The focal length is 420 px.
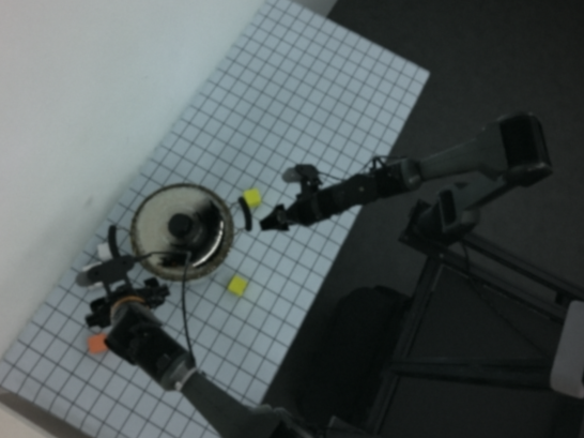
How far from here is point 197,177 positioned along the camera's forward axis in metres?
1.07

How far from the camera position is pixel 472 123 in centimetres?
214.1

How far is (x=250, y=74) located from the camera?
1.19m

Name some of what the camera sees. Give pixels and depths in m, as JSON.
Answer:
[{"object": "silver pot", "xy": [112, 229], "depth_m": 0.856}]

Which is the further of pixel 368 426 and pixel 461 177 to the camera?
pixel 461 177

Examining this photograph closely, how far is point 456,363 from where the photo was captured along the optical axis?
693 mm

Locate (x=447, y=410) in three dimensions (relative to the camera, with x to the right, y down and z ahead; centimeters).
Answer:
(34.7, 42.8, 95.8)

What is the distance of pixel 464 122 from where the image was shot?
2137 millimetres

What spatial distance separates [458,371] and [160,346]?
1.497 ft

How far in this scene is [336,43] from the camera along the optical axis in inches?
49.48

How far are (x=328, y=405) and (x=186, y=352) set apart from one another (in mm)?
1048

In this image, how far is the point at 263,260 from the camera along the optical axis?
1027 mm

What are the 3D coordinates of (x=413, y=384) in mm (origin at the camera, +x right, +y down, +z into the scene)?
(273, 374, 966)

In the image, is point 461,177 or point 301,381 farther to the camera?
point 461,177

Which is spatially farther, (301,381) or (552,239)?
(552,239)

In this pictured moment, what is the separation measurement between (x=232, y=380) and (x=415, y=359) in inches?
15.53

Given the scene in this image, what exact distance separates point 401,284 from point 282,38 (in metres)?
1.12

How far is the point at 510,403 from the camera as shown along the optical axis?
3.220 ft
